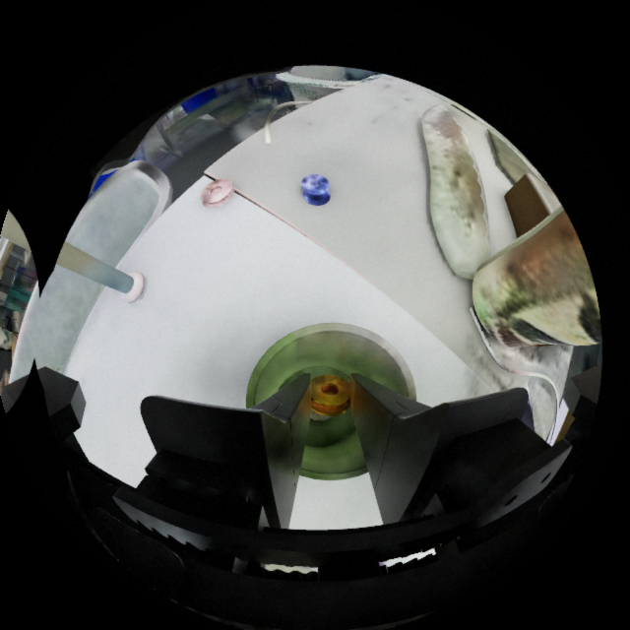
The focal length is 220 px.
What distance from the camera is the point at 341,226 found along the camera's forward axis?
0.177 metres

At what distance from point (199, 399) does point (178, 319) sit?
0.216ft

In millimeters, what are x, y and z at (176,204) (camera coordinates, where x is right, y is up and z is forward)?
(-145, 116, 184)

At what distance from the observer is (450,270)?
0.170 m

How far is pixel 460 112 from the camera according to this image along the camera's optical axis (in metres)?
0.251

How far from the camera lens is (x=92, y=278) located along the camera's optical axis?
0.108 meters

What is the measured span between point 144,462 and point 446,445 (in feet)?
0.767

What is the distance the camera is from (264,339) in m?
0.157

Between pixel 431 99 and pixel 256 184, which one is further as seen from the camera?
pixel 431 99

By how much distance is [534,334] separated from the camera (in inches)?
4.11

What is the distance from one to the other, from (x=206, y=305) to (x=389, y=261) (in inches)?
5.91

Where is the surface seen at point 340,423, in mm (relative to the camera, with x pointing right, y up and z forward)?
(17, -74, 140)

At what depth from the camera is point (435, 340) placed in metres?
0.157

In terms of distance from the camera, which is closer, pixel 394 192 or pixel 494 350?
pixel 494 350

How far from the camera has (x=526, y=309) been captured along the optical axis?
10.2cm

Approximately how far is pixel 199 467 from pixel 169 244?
205 millimetres
